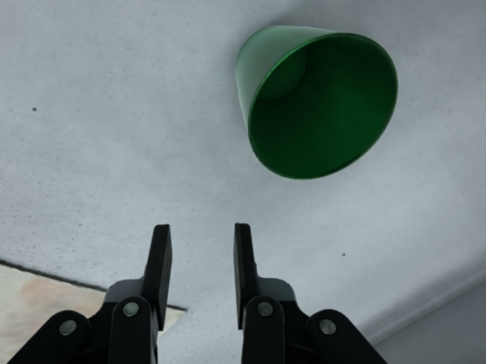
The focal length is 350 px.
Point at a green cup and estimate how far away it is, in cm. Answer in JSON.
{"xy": [282, 91], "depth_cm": 25.1}
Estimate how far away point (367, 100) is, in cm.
19.5
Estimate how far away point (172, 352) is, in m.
0.429
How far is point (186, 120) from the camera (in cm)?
25.3
